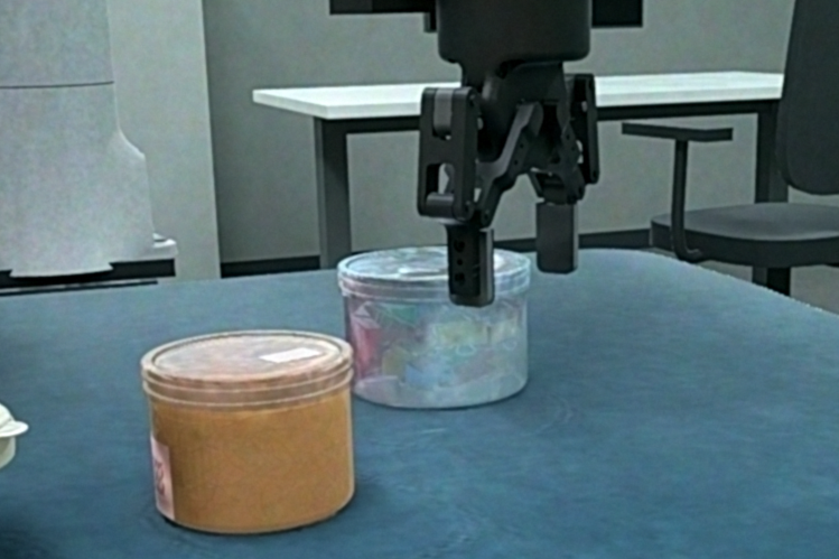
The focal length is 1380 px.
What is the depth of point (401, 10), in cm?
67.8
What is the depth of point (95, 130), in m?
1.057
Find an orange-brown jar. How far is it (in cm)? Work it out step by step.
Pixel: (223, 490)
Endpoints: (153, 469), (352, 456)
Span in pixels = √((352 − 153)² + (469 − 456)²) = 199 px
Real span ≈ 7.9 cm
Distance from the camera = focal length × real span / span in pixels = 1380 × 7.9 / 199 = 54.8 cm
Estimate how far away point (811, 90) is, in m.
2.542
